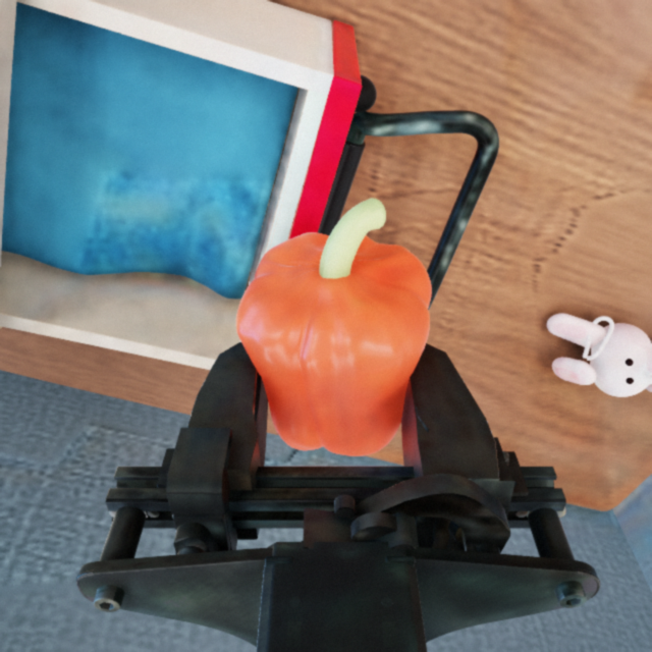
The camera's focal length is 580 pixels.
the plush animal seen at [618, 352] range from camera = 29.5 cm.
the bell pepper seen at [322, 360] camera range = 13.0 cm.
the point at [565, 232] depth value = 28.1 cm.
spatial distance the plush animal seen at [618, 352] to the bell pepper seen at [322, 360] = 22.3 cm.
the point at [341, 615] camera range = 9.9 cm.
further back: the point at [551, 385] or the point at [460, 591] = The point at [551, 385].
